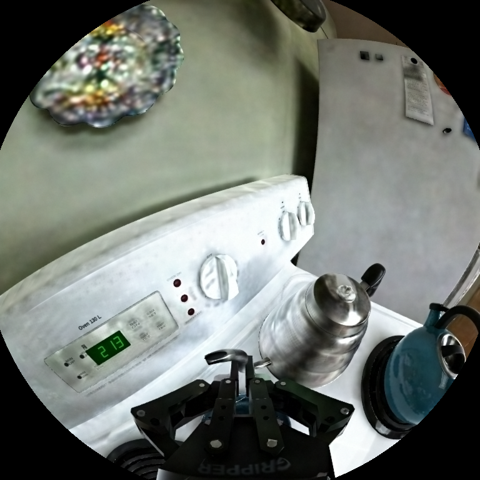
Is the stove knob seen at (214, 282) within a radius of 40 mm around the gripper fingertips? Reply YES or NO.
NO
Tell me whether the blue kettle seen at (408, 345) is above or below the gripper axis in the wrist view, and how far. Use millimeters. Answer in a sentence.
That's 55 mm down, gripper frame.
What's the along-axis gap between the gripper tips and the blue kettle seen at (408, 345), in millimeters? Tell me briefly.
Something like 22 mm.
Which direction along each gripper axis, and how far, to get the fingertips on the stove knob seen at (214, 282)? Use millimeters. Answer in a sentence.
Go 28 mm left, 77 mm up and 31 mm forward.
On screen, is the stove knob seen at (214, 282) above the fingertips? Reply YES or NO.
YES.
